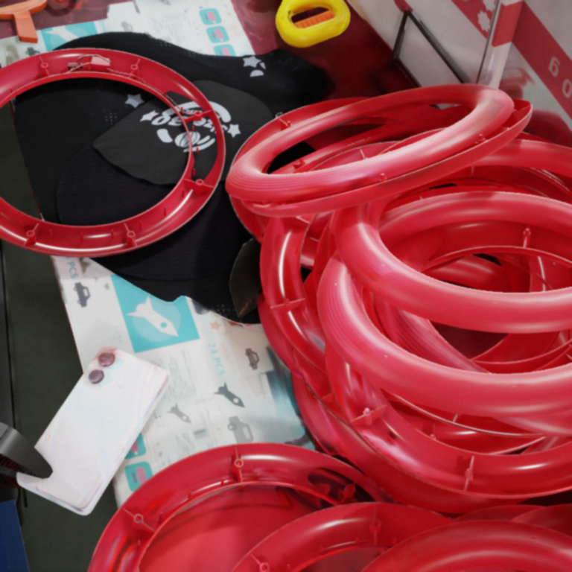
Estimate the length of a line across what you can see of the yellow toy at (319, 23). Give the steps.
Physical span ≈ 9.0 cm
Endpoints: (275, 23), (348, 23)
Span in the image = 348 - 275 = 73 px
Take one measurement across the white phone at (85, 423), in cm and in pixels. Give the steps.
Physical span ≈ 7.7 cm
Endpoints: (60, 407), (129, 450)
Span in the image = √((129 - 60)² + (450 - 407)²) = 81 px
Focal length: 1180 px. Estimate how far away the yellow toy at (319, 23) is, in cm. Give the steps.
Depth = focal length · physical span / span in the image = 1180 · 9.0 / 73 = 145.5 cm
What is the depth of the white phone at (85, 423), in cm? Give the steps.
Depth = focal length · physical span / span in the image = 1180 · 7.7 / 81 = 112.2 cm
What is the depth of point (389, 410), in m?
1.00
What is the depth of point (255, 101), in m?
1.38
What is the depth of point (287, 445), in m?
1.09
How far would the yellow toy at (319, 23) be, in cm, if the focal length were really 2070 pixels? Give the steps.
Depth = focal length · physical span / span in the image = 2070 · 9.0 / 73 = 255.2 cm
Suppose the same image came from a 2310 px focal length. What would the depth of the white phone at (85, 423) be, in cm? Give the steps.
Depth = focal length · physical span / span in the image = 2310 · 7.7 / 81 = 219.6 cm
